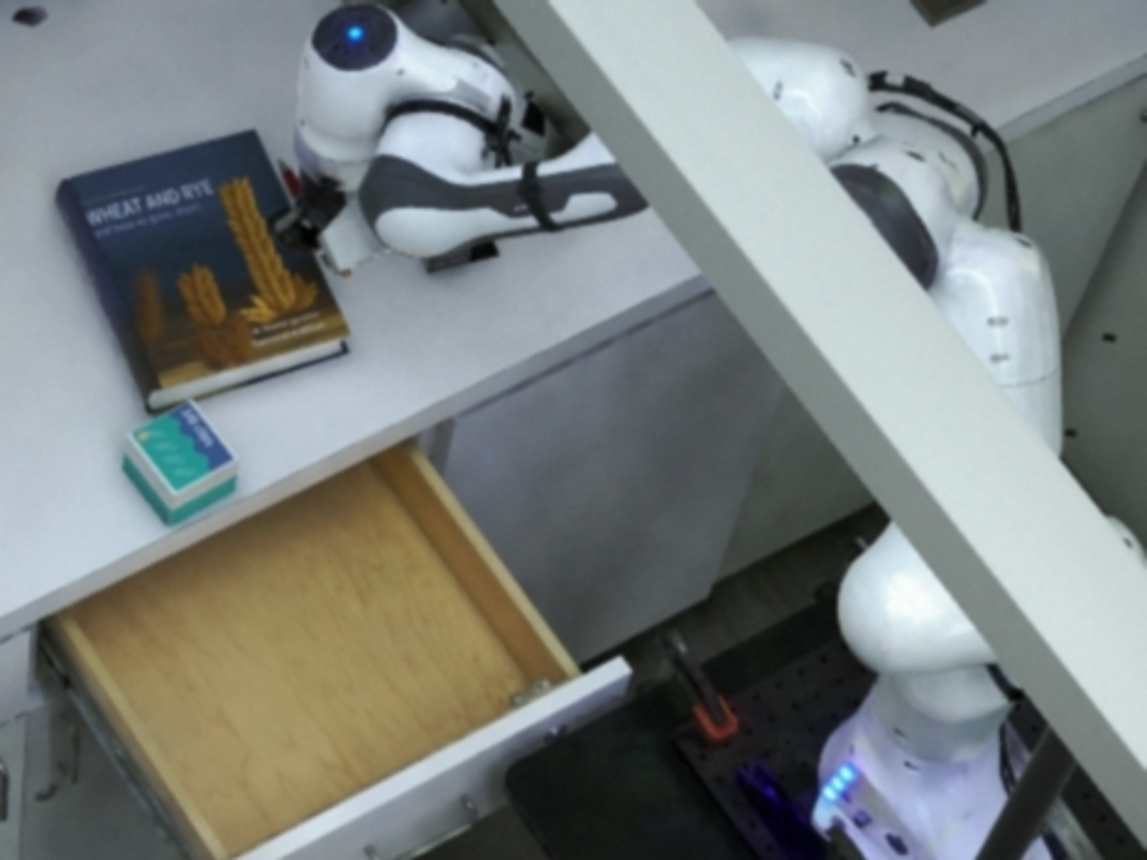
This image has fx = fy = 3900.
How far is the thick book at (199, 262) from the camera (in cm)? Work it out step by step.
Physical size ≈ 24.0 cm
Opposite edges: (152, 155), (254, 384)
Apparent size = √((254 − 152)² + (384 − 155)²) = 251 px
Depth = focal length × physical size / apparent size = 3900 × 24.0 / 251 = 372.9 cm
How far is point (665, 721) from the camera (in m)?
3.473
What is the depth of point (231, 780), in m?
3.494
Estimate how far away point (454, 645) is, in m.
3.584
